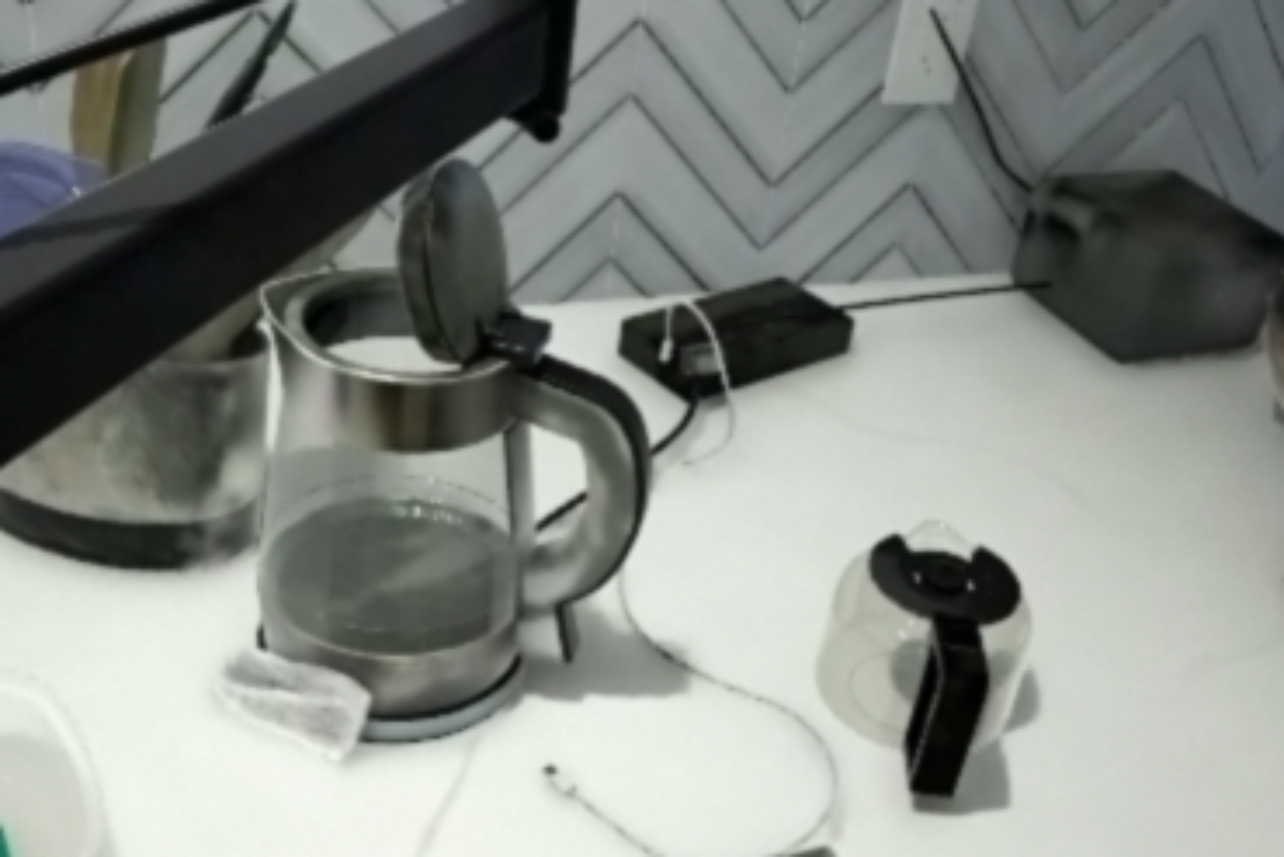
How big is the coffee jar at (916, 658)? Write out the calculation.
Actual span ~ 14.1 cm
Opposite edges: (860, 735), (995, 552)
Span in pixels = sqrt((995 - 860)**2 + (735 - 552)**2) = 227 px
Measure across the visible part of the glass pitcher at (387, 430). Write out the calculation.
Actual span ~ 26.0 cm
Opposite edges: (285, 277), (544, 665)
Span in pixels = sqrt((544 - 285)**2 + (665 - 277)**2) = 467 px
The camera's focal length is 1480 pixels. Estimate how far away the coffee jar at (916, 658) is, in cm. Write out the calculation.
Depth = focal length * actual span / span in pixels = 1480 * 14.1 / 227 = 91.9 cm
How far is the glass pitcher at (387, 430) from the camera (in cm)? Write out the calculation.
Depth = focal length * actual span / span in pixels = 1480 * 26.0 / 467 = 82.4 cm
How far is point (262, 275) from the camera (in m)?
0.27
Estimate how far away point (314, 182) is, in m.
0.28
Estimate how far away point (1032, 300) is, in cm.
146.9
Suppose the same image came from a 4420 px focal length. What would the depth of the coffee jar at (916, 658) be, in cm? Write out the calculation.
Depth = focal length * actual span / span in pixels = 4420 * 14.1 / 227 = 274.5 cm
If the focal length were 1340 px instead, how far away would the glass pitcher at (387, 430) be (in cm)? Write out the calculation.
Depth = focal length * actual span / span in pixels = 1340 * 26.0 / 467 = 74.6 cm
